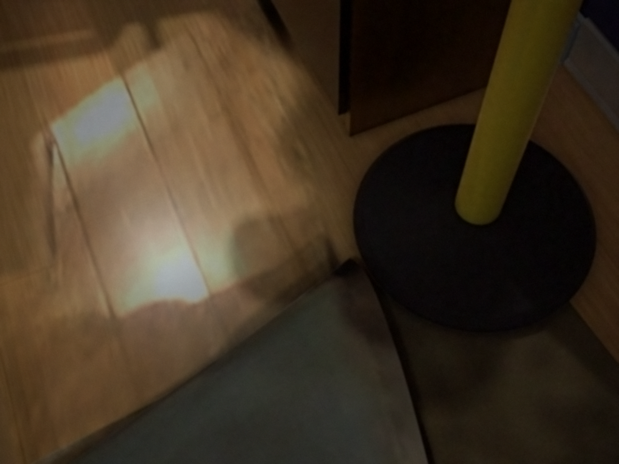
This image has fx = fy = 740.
Estimate the distance from the camera to the spot at pixel <474, 386>.
Answer: ~96.6 centimeters
How far away does the barrier post @ <456, 215> sit from the point where this was shot?
Answer: ~103.4 centimeters
please estimate depth for the spot at pixel <455, 11>
Answer: ~103.0 centimeters
Depth to the spot at pixel <73, 232>, please.
Answer: ~110.3 centimeters
What is the depth value of the spot at pixel <606, 33>?
Answer: ~113.3 centimeters
Tell me the distance between the camera and the spot at pixel <324, 45>.
Answer: ~106.7 centimeters
